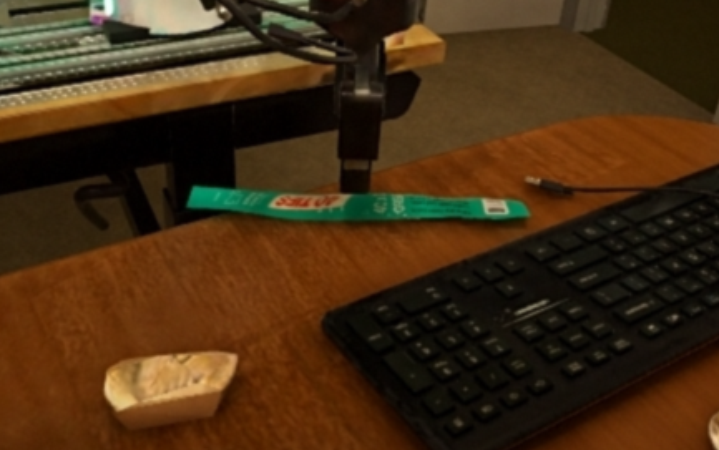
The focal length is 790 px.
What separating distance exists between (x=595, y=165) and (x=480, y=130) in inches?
64.62

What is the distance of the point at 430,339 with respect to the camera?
19.23 inches

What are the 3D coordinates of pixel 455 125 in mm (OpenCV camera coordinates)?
(283, -295, 2334)

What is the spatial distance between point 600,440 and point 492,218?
0.20 meters

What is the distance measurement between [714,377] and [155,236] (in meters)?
0.38

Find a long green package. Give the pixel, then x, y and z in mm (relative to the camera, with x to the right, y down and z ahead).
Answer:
(487,210), at (98, -12, 616)

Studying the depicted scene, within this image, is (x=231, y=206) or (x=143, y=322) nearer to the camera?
(x=143, y=322)

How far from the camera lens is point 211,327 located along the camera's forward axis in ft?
1.67

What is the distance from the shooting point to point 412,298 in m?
0.52

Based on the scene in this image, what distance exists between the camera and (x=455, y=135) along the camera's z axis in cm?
228.6

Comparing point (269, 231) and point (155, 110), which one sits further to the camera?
point (155, 110)

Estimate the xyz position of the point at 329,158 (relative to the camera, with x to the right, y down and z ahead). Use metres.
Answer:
(-0.082, -0.182, 2.147)

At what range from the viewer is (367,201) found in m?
0.61

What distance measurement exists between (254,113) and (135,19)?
174mm

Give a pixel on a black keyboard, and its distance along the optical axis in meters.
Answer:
(457, 374), 0.461 meters

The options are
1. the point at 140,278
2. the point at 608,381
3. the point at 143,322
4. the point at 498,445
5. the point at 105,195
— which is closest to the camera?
the point at 498,445

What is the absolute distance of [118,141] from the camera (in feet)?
2.80

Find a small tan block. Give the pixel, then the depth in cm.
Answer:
[196,384], 43.6 cm

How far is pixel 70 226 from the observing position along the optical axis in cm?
184.1

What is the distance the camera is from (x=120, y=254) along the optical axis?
56.1 cm
